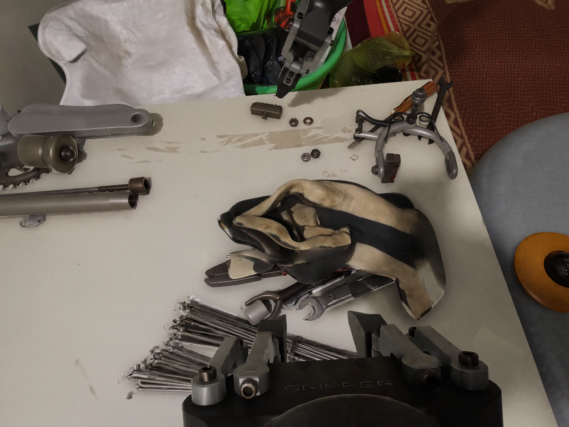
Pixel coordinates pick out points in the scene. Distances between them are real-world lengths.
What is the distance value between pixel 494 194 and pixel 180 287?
410mm

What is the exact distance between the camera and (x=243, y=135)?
0.492 m

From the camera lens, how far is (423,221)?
0.399 meters

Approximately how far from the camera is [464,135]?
0.855 m

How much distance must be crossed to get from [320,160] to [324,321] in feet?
0.637

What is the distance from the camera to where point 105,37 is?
0.625 metres

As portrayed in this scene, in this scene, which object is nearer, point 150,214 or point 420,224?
point 420,224

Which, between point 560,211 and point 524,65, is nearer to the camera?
point 560,211

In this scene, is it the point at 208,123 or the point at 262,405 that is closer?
the point at 262,405

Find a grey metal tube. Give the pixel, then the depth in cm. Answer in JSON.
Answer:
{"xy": [31, 206], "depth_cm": 43.4}

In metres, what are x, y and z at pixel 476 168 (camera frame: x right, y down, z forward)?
(0.285, -0.066, 0.567)

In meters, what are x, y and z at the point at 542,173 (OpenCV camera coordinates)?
(0.334, -0.052, 0.495)

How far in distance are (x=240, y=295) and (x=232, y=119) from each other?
23.9 cm

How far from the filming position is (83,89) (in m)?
0.578

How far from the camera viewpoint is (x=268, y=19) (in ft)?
3.306

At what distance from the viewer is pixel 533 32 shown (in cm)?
100.7

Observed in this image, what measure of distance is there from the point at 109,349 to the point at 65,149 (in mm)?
242

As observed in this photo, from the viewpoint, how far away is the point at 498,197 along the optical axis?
49.6cm

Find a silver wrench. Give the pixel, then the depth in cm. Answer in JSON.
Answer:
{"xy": [328, 300], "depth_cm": 38.0}

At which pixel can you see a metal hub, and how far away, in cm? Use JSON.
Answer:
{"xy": [24, 149], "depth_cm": 44.6}
